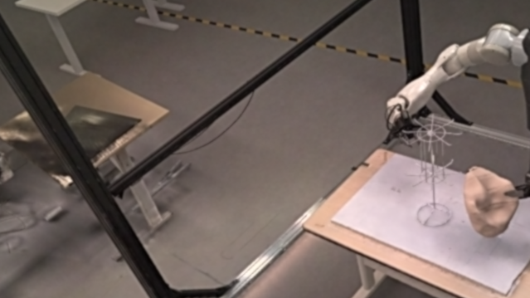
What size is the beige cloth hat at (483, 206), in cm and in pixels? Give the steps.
Actual span ~ 20.5 cm
Edge pixels: (473, 227), (498, 176)
Apparent span = sqrt((498 - 473)**2 + (227 - 176)**2) = 57 px
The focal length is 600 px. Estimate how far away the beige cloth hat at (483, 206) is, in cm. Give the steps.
Depth = focal length * actual span / apparent span = 600 * 20.5 / 57 = 215.8 cm
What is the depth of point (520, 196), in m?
2.07
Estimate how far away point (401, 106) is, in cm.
244.1
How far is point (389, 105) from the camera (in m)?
2.52
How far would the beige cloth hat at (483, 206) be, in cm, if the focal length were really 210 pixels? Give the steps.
Depth = focal length * actual span / apparent span = 210 * 20.5 / 57 = 75.5 cm
